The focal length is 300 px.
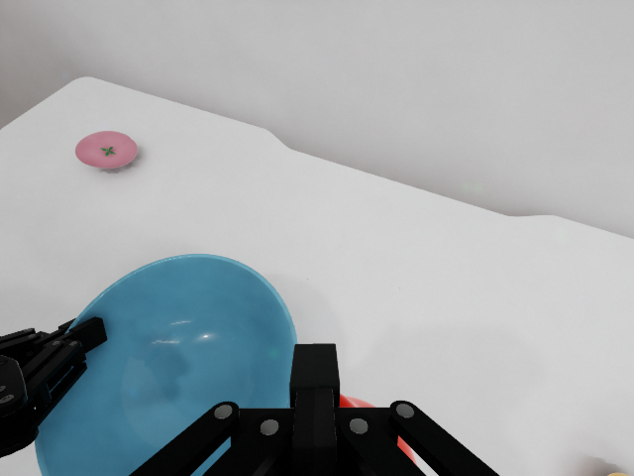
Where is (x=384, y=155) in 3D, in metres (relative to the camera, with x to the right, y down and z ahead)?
(0.099, -0.121, 0.432)

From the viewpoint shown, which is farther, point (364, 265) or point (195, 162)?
point (195, 162)

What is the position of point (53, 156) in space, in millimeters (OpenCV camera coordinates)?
(-385, -120, 434)

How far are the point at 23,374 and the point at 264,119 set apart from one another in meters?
0.418

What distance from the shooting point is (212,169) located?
1.382 ft

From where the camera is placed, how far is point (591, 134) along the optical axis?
0.304 m

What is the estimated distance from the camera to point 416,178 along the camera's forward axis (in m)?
0.443

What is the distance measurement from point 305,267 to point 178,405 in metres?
0.176

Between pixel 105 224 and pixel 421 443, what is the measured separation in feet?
1.412

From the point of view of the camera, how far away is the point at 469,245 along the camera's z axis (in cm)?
35.7

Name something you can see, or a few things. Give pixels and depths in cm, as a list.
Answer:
- pink tomato (102, 147): 38.7 cm

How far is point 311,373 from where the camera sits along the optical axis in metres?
0.071

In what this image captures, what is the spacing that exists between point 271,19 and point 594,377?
50.1 cm

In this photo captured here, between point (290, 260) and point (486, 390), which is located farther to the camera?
point (290, 260)

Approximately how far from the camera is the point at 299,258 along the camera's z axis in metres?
0.347

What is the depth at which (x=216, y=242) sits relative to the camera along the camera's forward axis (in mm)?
358

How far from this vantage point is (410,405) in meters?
0.061

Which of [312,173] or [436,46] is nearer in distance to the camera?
[436,46]
